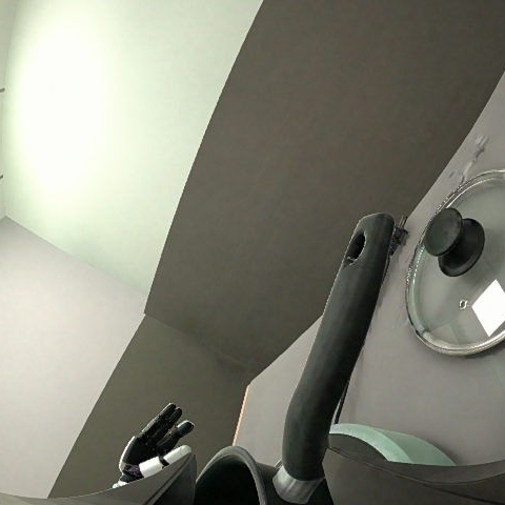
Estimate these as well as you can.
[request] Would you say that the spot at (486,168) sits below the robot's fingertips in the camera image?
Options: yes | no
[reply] no
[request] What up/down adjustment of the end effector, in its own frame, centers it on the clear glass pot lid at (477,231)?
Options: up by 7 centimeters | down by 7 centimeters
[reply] up by 7 centimeters
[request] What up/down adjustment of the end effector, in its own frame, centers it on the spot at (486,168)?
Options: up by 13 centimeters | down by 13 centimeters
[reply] up by 13 centimeters
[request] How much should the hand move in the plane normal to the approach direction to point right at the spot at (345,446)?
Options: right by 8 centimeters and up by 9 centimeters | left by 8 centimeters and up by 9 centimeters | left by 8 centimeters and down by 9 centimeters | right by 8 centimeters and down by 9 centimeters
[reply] right by 8 centimeters and down by 9 centimeters
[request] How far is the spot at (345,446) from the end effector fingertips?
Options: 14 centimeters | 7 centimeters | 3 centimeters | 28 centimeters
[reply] 14 centimeters
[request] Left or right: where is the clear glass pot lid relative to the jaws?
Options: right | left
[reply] right
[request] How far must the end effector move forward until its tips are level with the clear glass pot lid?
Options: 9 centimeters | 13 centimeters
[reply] 13 centimeters
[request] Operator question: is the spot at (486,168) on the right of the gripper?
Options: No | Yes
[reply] Yes
